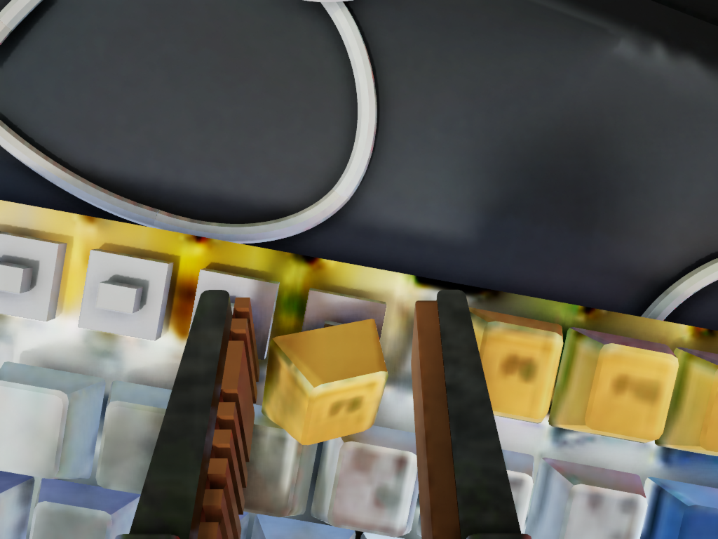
point <714, 246> distance to camera (cm)	16.0
front-most of the yellow keycap seen at <320, 399>, the white keyboard cable seen at <134, 215>	yellow keycap
measured depth of point <514, 99> (cm)	15.9
